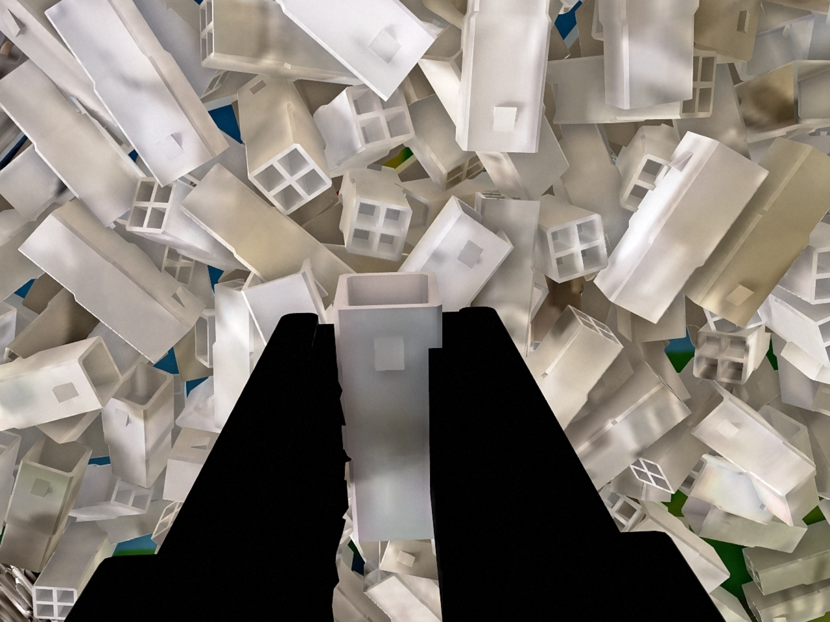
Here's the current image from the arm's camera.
Relative to the end effector, the white connector at (x=747, y=440) falls on the right.
The up/down offset of the white connector at (x=747, y=440) from the tool axis, in the gripper frame, is 4 centimetres down.
The distance between the lens and the white connector at (x=747, y=440) is 12 centimetres.
